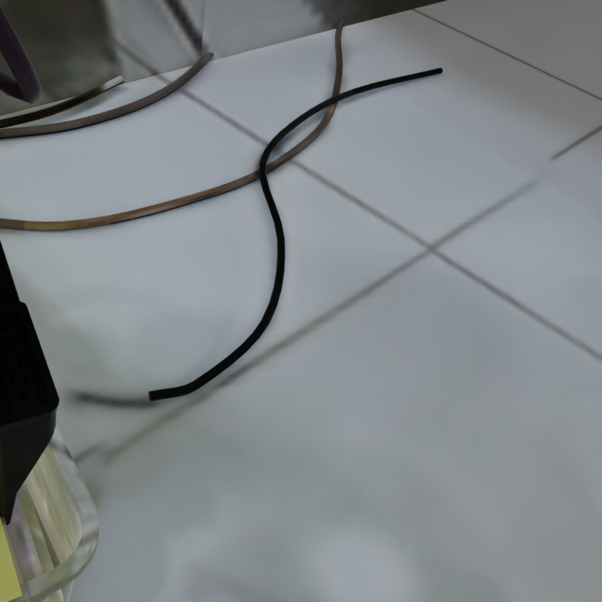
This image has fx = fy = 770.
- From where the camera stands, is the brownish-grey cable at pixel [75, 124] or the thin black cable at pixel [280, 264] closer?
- Closer: the thin black cable
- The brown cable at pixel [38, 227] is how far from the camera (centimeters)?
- The brown cable at pixel [38, 227] sits about 56 centimeters away.
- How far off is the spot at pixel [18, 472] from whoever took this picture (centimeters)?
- 29 centimeters or so.
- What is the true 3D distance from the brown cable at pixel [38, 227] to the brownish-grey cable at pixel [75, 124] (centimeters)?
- My estimate is 14 centimeters.
